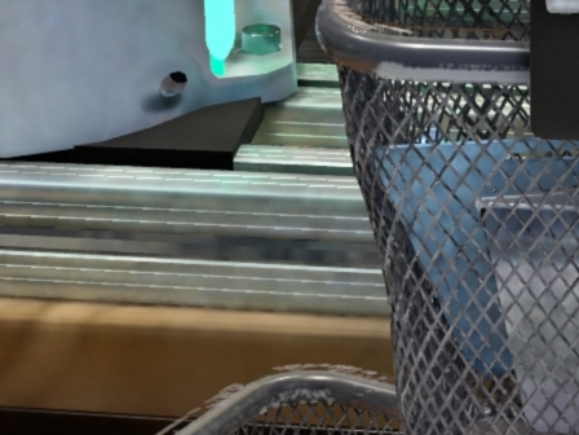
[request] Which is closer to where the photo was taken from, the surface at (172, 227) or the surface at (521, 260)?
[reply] the surface at (521, 260)
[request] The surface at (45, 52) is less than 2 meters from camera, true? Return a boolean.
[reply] true
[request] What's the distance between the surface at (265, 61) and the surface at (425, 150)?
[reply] 0.438 meters
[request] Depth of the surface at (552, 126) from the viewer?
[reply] 0.476 meters
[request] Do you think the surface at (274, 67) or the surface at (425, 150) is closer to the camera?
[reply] the surface at (425, 150)
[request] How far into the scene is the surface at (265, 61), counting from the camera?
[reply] 0.937 meters
